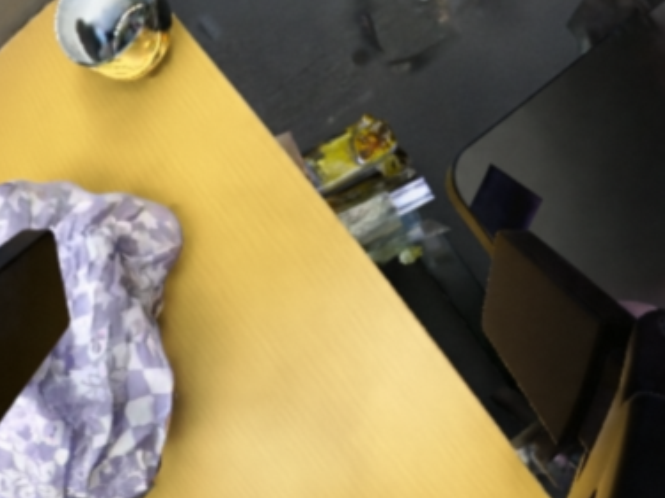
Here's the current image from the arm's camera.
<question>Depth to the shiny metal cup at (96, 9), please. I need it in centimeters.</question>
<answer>28.7 centimeters.</answer>
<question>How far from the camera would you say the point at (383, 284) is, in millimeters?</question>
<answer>284 millimeters.</answer>
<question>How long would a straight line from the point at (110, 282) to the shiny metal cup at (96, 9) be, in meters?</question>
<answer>0.204 meters.</answer>
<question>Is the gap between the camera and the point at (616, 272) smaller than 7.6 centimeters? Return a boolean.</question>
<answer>False</answer>
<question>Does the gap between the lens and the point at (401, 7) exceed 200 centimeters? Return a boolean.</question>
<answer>False</answer>
